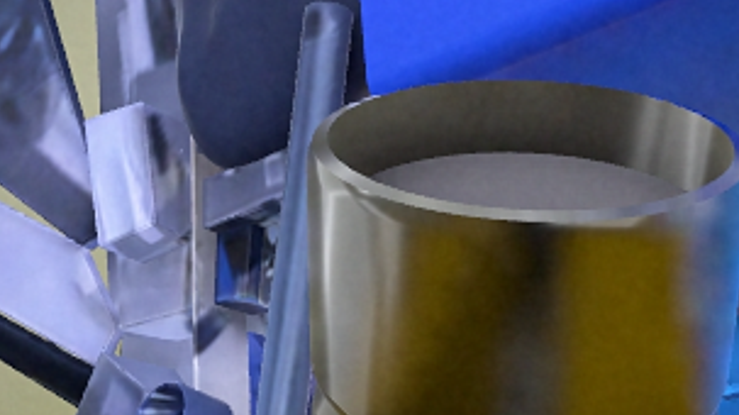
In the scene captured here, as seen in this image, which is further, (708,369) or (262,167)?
(262,167)

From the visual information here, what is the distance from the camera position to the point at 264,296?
45.0 centimetres

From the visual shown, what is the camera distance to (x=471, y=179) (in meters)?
0.07

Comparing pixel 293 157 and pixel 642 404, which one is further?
pixel 293 157

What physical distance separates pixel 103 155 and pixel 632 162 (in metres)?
0.42

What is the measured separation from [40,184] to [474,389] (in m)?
0.44

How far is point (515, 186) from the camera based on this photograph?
0.07 metres

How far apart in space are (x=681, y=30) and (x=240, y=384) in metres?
0.26

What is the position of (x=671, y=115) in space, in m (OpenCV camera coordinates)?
(0.015, -0.005, 0.066)

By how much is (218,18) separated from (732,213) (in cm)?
40.5

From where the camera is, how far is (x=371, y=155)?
0.221 feet

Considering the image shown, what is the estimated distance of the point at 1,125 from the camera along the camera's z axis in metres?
0.48

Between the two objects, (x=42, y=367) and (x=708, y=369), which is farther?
(x=42, y=367)

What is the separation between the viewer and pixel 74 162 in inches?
18.98

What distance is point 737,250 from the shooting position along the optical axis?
0.187 ft

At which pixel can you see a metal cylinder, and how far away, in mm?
[506,364], 54 mm

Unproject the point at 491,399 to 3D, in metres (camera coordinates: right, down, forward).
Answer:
(0.005, 0.008, 0.054)

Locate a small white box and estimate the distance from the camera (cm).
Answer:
(142, 179), 46.2 cm

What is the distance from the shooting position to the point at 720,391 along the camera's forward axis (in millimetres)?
60
